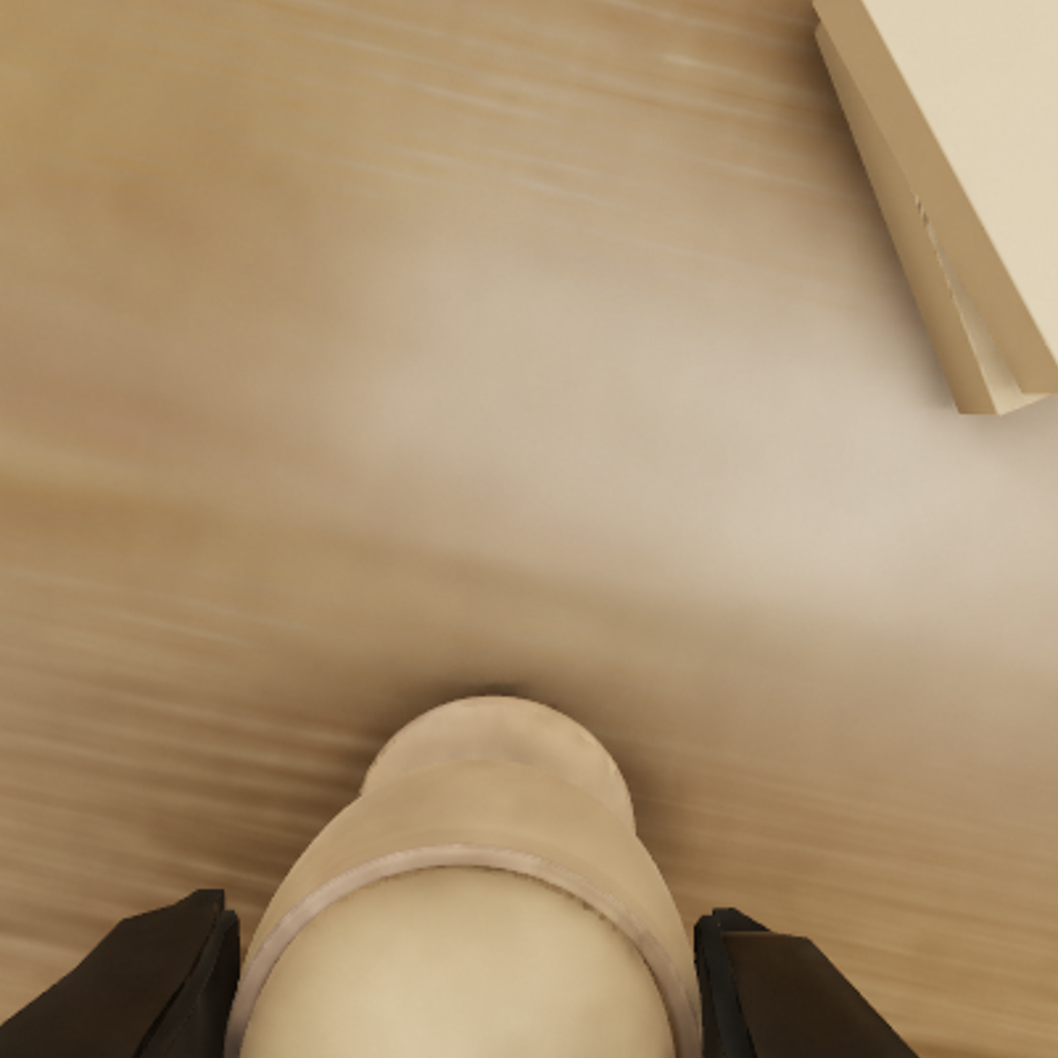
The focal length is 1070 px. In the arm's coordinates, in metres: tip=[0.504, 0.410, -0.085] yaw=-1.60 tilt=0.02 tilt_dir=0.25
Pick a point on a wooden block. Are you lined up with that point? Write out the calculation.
Wooden block: pixel (1035, 83)
Spot straight below the gripper: (475, 966)
Offset right in the picture ≈ 0.067 m
Offset up in the picture ≈ 0.103 m
Picture right, in the arm's axes = (cos(yaw), sin(yaw)) = (cos(-1.60), sin(-1.60)) = (-0.029, -1.000)
Picture up, in the arm's axes = (-sin(yaw), cos(yaw)) = (1.000, -0.029)
Move = offset right × picture right + offset up × picture up = 0.067 × (-0.029, -1.000) + 0.103 × (1.000, -0.029) = (0.101, -0.070) m
Target = tip + move = (0.504, 0.410) + (0.101, -0.070) = (0.605, 0.340) m
Distance to move = √(0.101² + (-0.070)²) = 0.123 m
Lined up (within 0.02 m)? 0.123 ≥ 0.02, so no
